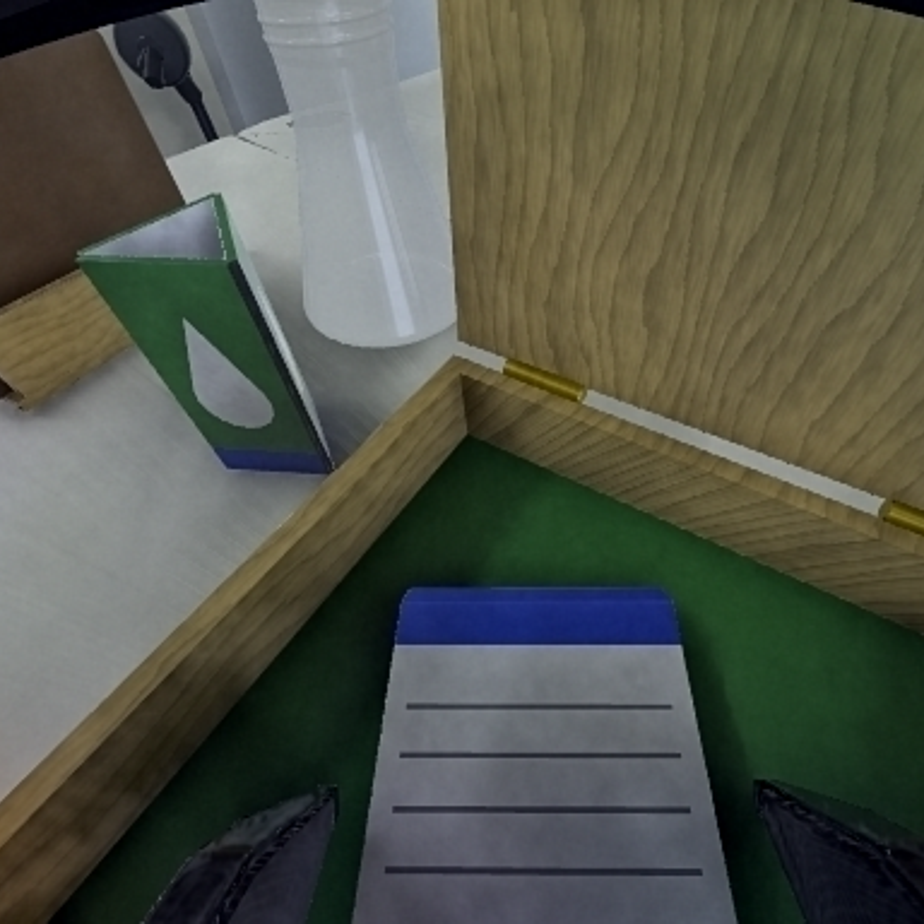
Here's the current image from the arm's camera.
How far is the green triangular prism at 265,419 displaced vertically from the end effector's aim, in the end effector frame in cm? Up by 7.0 centimetres
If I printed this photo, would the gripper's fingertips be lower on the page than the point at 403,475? Yes
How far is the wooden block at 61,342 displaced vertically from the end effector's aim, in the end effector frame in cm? Up by 10.6 centimetres
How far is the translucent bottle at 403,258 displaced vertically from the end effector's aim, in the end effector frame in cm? Up by 14.4 centimetres
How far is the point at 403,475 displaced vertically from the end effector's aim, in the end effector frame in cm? Up by 5.4 centimetres
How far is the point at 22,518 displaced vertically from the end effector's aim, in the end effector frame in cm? Up by 3.3 centimetres
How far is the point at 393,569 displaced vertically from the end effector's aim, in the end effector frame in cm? Up by 3.1 centimetres
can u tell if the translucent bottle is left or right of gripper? Left
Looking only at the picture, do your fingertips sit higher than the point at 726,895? Yes
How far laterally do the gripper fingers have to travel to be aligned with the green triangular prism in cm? Left by 9.4 centimetres
